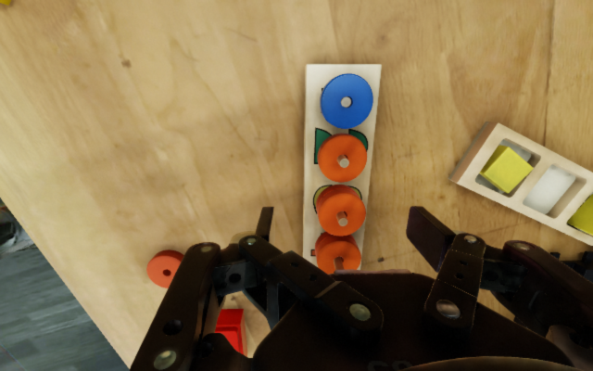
Tell me the distance from the camera to the wooden tray at (x=547, y=180).
(A) 436 millimeters
(B) 220 millimeters
(C) 863 millimeters
B
Which sits further from the lens, point (x=269, y=339) or the yellow block at (x=502, y=160)?
(A) point (x=269, y=339)
(B) the yellow block at (x=502, y=160)
B
Depth estimate for the orange ring at (x=356, y=161), please.
(A) 113 millimeters
(B) 321 millimeters
(C) 190 millimeters
(D) 67 millimeters
C
I need to know which of point (x=561, y=69) and point (x=85, y=281) is farther from the camera.
(A) point (x=561, y=69)
(B) point (x=85, y=281)
B
Which one is less deep in the scene, the blue ring at (x=330, y=113) or point (x=203, y=347)?
(A) point (x=203, y=347)
(B) the blue ring at (x=330, y=113)
A
Find the depth of point (x=240, y=97).
(A) 385 millimeters
(B) 194 millimeters
(C) 273 millimeters
(D) 138 millimeters
B
depth of point (x=556, y=142)
(A) 624 millimeters
(B) 437 millimeters
(C) 214 millimeters
(D) 306 millimeters
C
depth of point (x=133, y=76)
(A) 380 millimeters
(B) 187 millimeters
B
